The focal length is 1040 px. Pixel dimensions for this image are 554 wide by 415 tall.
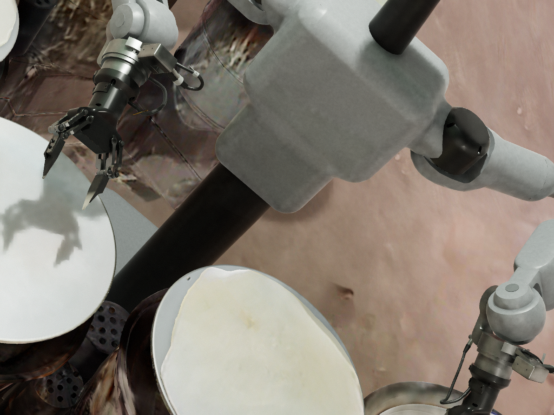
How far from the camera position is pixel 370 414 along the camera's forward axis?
6.367ft

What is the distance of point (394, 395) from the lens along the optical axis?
79.11 inches

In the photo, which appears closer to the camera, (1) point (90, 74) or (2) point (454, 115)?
(2) point (454, 115)

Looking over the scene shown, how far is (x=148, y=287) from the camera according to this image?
2115mm

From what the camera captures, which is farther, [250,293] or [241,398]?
[250,293]

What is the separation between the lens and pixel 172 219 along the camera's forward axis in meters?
2.04

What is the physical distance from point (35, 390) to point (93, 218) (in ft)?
1.13

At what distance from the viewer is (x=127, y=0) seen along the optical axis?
1.55 metres

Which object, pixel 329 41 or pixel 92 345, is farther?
pixel 92 345

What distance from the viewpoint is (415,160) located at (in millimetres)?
1759

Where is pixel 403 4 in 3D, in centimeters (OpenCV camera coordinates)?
(19.7, -31.6, 161.1)

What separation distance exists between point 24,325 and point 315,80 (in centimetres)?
61.0

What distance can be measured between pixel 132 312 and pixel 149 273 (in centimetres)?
43.0

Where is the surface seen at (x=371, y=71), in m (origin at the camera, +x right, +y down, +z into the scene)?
(0.150, -0.217, 1.650)

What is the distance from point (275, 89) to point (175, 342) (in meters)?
0.46

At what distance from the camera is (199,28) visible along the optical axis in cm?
270.2

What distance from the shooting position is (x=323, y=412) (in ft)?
5.45
